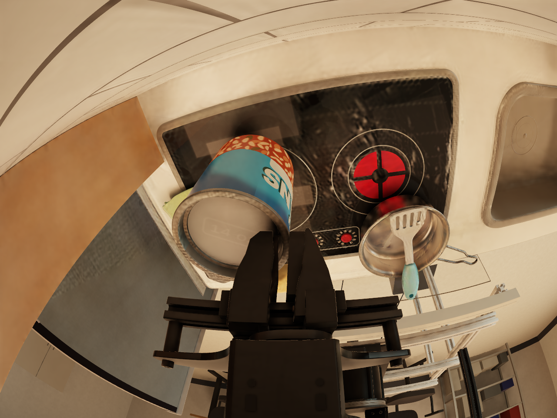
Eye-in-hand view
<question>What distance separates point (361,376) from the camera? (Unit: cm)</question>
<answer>about 29.3 centimeters</answer>
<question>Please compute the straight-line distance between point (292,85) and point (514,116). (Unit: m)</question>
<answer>about 0.306 meters</answer>
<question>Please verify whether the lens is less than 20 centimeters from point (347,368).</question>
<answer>yes</answer>
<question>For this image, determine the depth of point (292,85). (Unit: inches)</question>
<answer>about 7.1 inches</answer>
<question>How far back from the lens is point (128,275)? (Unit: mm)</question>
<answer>about 295 millimeters</answer>
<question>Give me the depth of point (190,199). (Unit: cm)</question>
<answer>about 11.6 centimeters</answer>
